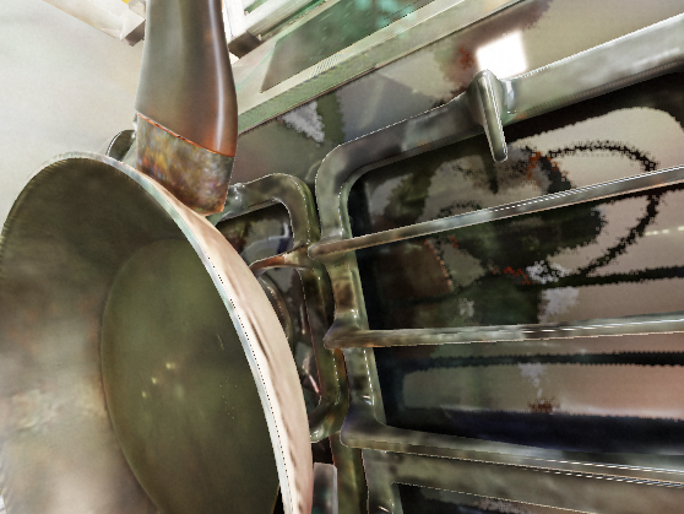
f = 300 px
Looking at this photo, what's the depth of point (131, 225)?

Roughly 14.1 centimeters.

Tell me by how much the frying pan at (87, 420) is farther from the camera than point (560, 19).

By about 2.5 centimeters.

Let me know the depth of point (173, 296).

Point (173, 296) sits about 14.1 centimeters away.

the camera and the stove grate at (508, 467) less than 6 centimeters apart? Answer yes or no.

No.

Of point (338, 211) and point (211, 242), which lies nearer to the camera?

The closer one is point (211, 242).

